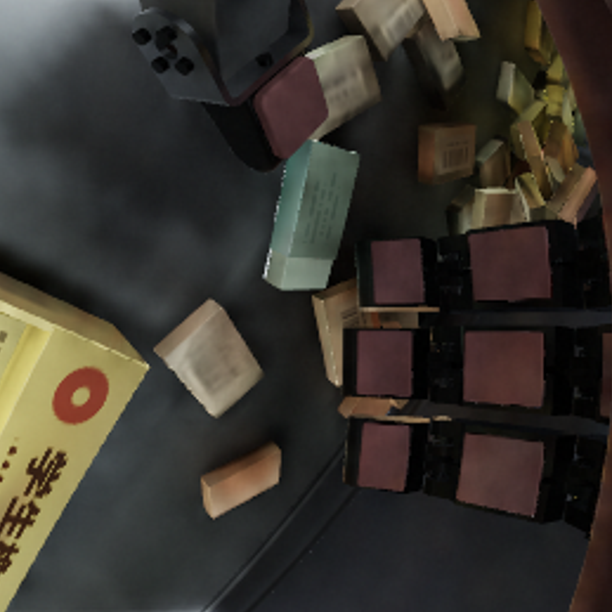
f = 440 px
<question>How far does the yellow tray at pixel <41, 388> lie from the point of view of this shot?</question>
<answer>Depth: 87 mm.</answer>
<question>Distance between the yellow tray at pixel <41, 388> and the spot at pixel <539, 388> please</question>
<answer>Close to 144 mm.</answer>
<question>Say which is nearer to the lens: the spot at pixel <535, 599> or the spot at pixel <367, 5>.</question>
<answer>The spot at pixel <367, 5> is nearer the lens.</answer>
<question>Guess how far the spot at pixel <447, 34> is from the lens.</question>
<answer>It's roughly 148 mm from the lens.</answer>
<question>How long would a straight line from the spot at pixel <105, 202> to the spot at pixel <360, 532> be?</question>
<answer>I'd say 229 mm.</answer>
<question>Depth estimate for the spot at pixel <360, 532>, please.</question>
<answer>239 mm or so.</answer>
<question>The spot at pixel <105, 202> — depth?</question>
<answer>Roughly 109 mm.</answer>
